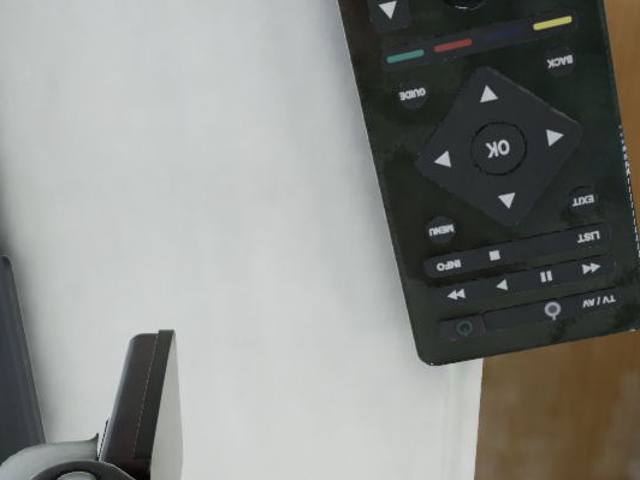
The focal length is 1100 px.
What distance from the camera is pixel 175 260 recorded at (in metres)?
0.286

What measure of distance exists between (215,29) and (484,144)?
7.1 centimetres

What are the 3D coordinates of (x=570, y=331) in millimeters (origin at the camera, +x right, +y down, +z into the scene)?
(59, 21, 261)

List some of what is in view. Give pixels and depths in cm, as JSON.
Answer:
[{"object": "black remote control", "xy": [503, 237], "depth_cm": 25.3}]

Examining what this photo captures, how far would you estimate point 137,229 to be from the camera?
0.931 ft

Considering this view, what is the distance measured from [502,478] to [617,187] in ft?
2.685

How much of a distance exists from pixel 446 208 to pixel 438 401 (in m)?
0.067

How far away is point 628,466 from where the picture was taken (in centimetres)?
101.5

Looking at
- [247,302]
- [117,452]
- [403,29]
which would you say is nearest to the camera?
[117,452]

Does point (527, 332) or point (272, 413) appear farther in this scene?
point (272, 413)

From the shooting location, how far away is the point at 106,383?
29.9cm

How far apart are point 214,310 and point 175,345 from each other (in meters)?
0.135

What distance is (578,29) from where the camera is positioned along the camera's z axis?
9.31 inches

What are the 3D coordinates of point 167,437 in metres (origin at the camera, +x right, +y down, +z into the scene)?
(-0.020, 0.026, 0.143)

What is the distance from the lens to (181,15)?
265 mm

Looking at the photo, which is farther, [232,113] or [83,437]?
[83,437]

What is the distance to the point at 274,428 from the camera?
0.989ft

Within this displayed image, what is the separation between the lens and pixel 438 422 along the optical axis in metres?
0.298
